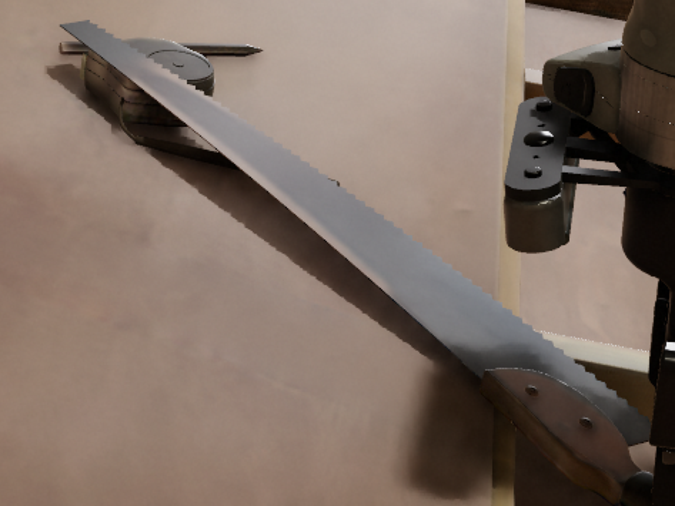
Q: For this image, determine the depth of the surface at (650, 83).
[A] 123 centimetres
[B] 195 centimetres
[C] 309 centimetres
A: [A] 123 centimetres
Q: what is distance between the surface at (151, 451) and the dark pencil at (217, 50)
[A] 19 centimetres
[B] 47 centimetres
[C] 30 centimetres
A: [B] 47 centimetres
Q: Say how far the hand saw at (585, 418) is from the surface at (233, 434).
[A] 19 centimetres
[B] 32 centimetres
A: [A] 19 centimetres
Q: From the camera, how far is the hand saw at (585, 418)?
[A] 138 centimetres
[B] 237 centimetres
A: [A] 138 centimetres
